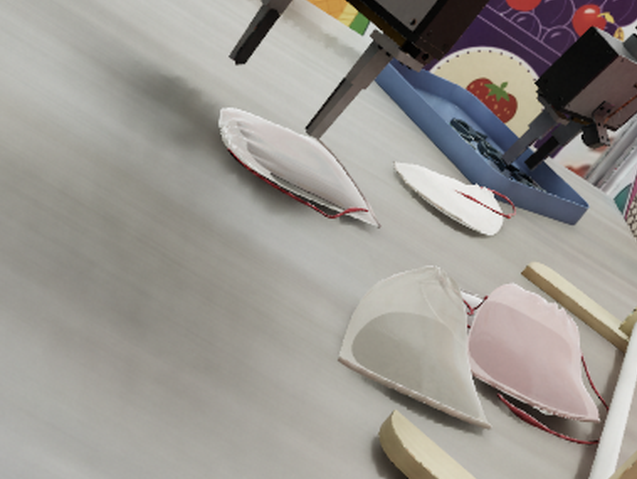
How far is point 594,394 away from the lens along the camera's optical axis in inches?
28.49

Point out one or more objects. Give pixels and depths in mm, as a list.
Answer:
- pale fabric pouch [283,155]: 698 mm
- pink fabric pouch [536,342]: 663 mm
- white fabric pouch [454,194]: 903 mm
- gray fabric pouch [429,345]: 577 mm

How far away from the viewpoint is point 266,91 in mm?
875

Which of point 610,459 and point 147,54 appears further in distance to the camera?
point 147,54

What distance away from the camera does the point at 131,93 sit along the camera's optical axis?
0.688 metres

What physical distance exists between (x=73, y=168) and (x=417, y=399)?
236mm

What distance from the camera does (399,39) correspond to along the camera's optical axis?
2.024 ft

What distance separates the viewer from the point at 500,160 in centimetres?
113.3

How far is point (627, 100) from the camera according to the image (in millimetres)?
1086

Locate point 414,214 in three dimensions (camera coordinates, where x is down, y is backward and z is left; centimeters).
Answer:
(-2.2, -82.8, -8.2)

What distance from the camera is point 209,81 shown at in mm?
807

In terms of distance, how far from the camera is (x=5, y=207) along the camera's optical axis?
0.472m

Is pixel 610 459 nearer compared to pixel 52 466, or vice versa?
pixel 52 466

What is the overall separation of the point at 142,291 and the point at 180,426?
93 mm

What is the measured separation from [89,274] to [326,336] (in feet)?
0.500

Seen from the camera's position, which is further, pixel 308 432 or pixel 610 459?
pixel 610 459

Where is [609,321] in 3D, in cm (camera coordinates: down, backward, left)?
(7.2, -84.8, -25.2)

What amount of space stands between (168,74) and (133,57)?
3.2cm
